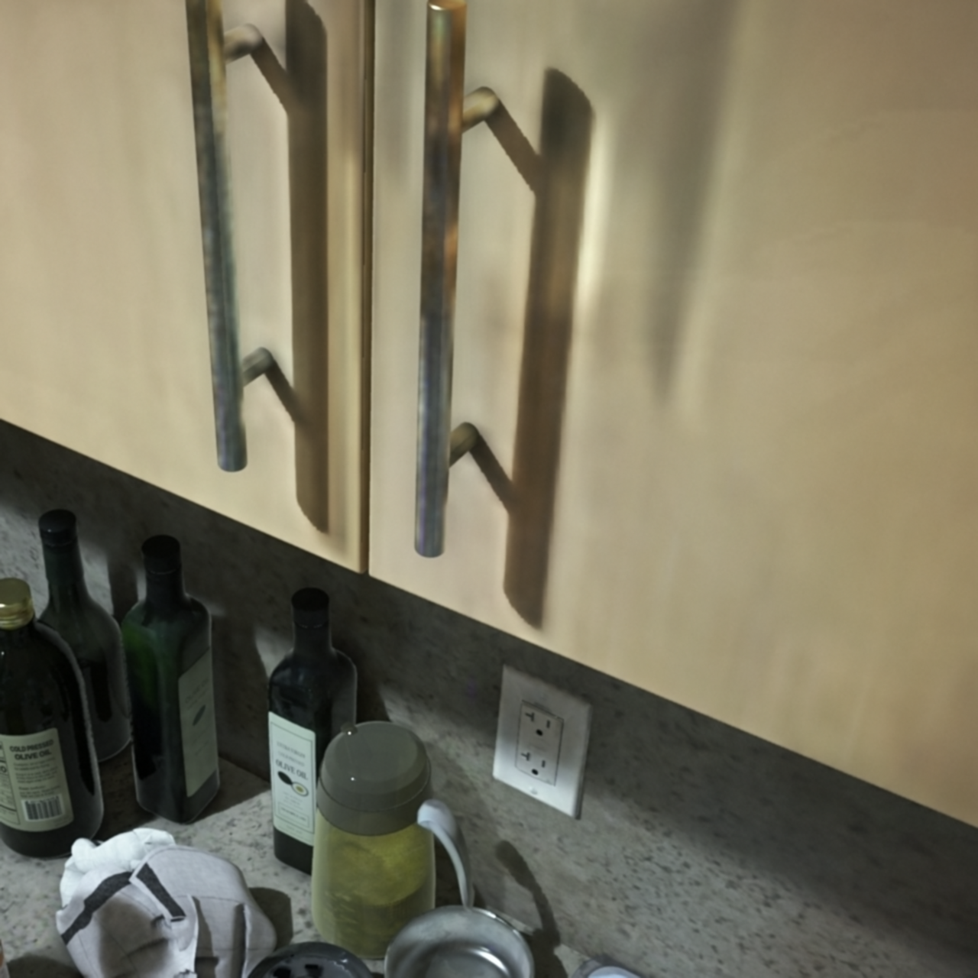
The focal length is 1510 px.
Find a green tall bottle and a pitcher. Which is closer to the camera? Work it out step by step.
Green tall bottle: at (166, 787), depth ≈ 122.9 cm
Pitcher: at (364, 837), depth ≈ 108.3 cm
Depths: 108.3 < 122.9
Closer: pitcher
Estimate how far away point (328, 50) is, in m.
0.50
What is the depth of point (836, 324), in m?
0.46
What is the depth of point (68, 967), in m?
1.14
